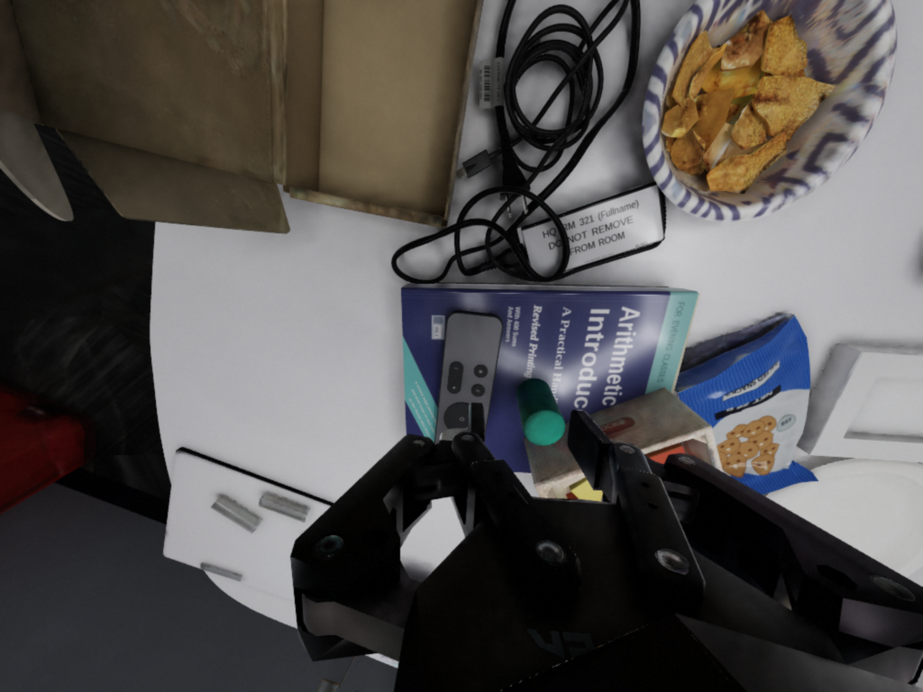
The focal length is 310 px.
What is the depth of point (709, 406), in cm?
27.7
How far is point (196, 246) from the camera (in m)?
0.29
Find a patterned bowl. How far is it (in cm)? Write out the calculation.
Position in the image: (857, 60)
Edge pixels: (642, 111), (879, 111)
Apparent size = 879 - 642 = 237 px
Real size ≈ 15.0 cm
Distance from the camera = focal length · real size / apparent size = 310 · 15.0 / 237 = 19.6 cm
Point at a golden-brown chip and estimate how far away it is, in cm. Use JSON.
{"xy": [705, 59], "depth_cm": 21.7}
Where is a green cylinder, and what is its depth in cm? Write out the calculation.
Position in the image: (535, 425)
Edge pixels: (521, 419), (556, 404)
Apparent size = √((556 - 521)² + (419 - 404)²) = 38 px
Real size ≈ 2.9 cm
Distance from the camera = focal length · real size / apparent size = 310 · 2.9 / 38 = 23.7 cm
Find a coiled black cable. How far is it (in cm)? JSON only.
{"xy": [528, 57], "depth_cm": 20.6}
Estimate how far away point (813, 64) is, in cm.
21.4
